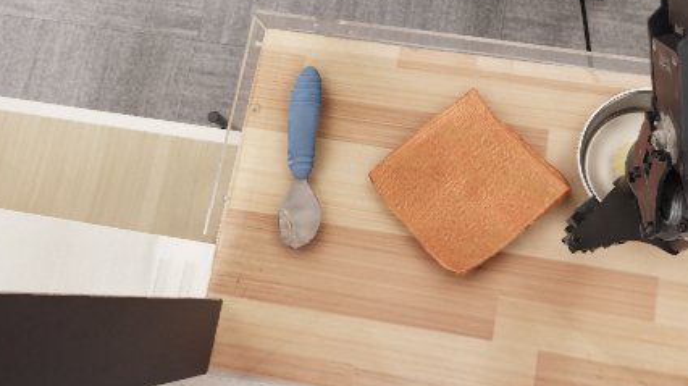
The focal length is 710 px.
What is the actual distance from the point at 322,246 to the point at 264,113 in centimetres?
10.6

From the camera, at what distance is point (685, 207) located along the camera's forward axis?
26.4cm

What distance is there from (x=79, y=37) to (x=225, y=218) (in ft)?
2.837

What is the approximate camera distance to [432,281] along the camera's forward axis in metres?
0.481

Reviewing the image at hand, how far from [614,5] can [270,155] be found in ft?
2.608

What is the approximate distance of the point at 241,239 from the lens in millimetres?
511

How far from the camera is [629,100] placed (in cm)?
45.5

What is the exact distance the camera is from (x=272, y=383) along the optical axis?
491mm

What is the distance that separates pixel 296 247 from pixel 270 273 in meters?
0.029

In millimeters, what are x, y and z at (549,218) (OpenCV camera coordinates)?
(140, 18, 473)

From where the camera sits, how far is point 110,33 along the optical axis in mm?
1240

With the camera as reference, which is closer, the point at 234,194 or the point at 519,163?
the point at 519,163

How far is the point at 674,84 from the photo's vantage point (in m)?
0.229

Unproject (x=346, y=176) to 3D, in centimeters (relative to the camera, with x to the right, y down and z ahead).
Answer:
(0.2, -1.2, 50.4)

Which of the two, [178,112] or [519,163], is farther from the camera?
[178,112]

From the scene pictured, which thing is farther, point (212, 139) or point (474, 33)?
point (474, 33)

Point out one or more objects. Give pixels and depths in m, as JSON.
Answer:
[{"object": "orange cloth", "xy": [449, 205], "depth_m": 0.477}, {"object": "blue-handled spoon", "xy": [304, 99], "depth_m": 0.504}]

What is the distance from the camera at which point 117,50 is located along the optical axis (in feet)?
4.044
